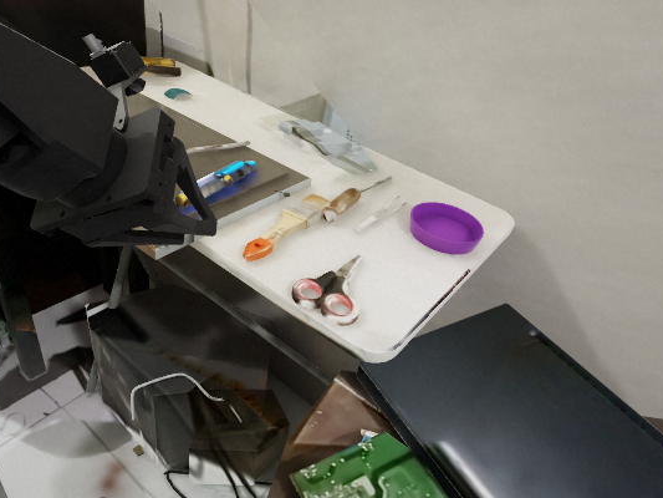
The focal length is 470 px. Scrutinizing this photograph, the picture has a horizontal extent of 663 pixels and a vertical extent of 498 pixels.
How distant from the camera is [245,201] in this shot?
1.884 ft

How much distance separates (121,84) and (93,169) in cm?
10.0

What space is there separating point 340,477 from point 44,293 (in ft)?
3.978

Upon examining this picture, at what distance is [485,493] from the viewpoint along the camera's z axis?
1.333ft

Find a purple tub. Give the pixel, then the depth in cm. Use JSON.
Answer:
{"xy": [426, 227], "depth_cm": 61.7}

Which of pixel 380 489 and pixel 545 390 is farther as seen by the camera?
pixel 545 390

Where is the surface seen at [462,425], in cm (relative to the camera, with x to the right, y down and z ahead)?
(12.8, 17.2, 46.0)

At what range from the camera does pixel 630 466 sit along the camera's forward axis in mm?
453

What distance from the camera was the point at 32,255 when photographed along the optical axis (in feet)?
4.092

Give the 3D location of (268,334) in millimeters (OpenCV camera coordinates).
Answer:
(-114, 154, 855)

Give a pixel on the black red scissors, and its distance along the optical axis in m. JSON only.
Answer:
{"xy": [325, 283], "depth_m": 0.480}

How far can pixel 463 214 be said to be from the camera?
632 mm

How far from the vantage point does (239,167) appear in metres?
0.595

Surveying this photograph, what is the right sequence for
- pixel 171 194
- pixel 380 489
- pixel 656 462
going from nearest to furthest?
pixel 171 194
pixel 380 489
pixel 656 462

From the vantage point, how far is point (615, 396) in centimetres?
52.5

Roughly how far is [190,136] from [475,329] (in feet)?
1.549

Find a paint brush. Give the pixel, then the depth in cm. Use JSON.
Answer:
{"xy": [266, 242], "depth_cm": 51.8}

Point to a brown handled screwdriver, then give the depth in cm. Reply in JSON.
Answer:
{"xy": [352, 197], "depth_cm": 61.5}

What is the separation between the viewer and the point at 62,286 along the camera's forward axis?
136.5 centimetres

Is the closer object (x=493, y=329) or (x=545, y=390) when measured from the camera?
(x=545, y=390)

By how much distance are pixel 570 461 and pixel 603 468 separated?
1.29 inches
